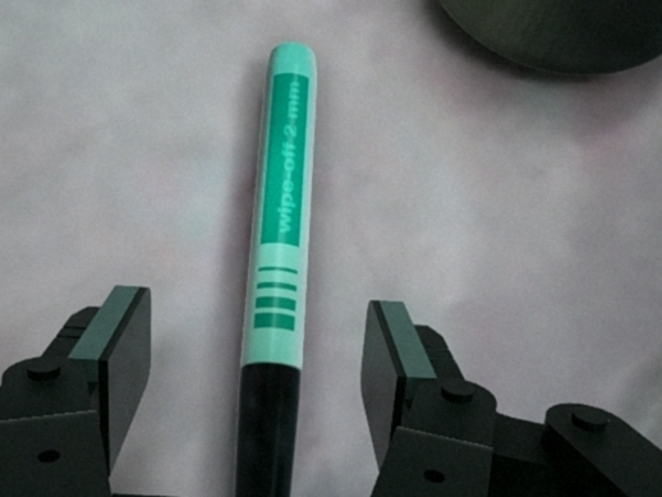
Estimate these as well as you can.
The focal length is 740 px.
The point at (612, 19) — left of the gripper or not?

No

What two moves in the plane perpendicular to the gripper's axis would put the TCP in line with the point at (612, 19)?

Right 10.3 cm; up 6.4 cm

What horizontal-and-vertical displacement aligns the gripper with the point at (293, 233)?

Right 0.8 cm; up 0.8 cm

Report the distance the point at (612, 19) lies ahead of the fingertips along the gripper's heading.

9.0 cm

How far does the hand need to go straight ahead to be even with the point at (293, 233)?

5.4 cm

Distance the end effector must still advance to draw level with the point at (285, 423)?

2.1 cm

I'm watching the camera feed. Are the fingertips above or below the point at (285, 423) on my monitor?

Above

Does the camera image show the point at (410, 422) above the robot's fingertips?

No

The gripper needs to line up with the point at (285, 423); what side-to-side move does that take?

Right 0.6 cm

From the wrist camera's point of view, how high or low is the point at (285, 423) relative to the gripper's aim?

Down 3.2 cm

